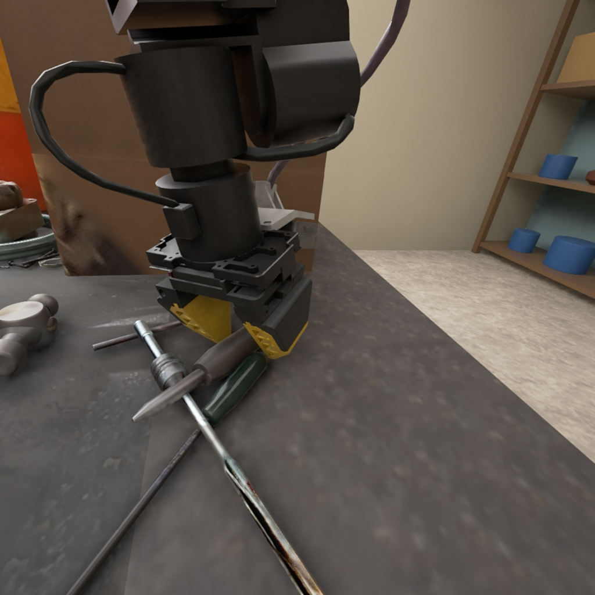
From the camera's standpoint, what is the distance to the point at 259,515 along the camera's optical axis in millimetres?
144

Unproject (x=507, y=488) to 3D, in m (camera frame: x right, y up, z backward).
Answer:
(0.125, -0.114, -0.185)

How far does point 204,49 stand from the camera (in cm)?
14.1

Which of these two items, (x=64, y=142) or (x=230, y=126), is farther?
(x=64, y=142)

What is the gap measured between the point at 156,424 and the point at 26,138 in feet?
1.75

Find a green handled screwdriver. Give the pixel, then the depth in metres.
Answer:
(104, 555), 0.135 metres

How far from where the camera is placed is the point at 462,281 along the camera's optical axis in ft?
5.56

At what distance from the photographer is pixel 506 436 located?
220mm

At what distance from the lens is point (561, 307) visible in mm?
1523

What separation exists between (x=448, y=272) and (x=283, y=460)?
6.066 feet

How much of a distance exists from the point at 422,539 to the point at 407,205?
6.533 feet

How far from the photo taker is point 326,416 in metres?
0.22

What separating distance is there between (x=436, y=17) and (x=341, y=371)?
194.8 centimetres

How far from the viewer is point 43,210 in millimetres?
533

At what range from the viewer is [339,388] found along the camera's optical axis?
245mm

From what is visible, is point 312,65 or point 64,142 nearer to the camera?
point 312,65

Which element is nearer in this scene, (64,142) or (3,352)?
(3,352)

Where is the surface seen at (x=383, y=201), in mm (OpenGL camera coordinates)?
(512, 571, -1869)
